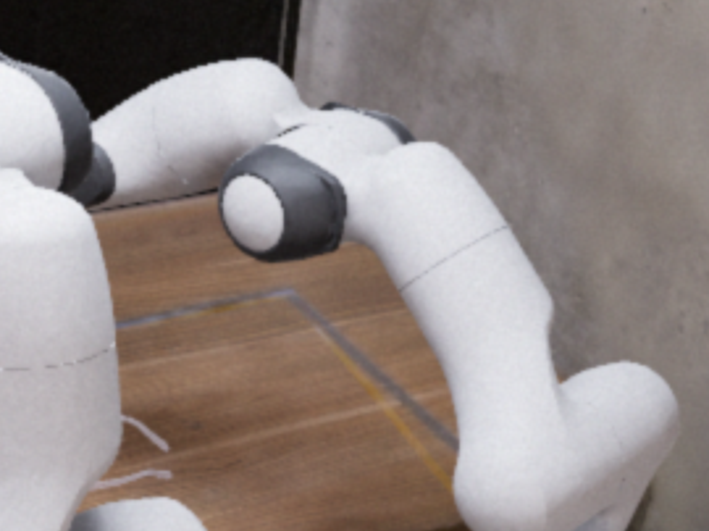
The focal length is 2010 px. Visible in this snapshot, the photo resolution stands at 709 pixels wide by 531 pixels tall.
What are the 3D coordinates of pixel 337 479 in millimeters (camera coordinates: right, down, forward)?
(-19, 238, 2230)

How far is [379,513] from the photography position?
2.188 m

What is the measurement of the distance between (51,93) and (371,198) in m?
0.381

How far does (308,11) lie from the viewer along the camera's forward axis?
2839mm

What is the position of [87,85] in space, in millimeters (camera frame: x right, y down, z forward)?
(-342, -230, 2598)

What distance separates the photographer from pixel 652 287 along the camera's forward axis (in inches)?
92.49

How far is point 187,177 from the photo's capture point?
1852 millimetres

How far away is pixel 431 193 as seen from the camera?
1701 mm

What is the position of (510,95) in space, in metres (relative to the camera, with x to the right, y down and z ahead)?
(0.193, -0.209, 2.510)

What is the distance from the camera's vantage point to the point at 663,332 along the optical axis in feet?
7.693

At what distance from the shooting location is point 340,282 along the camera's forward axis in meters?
2.614

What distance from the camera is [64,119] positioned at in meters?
1.420

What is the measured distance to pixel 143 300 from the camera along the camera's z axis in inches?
97.98
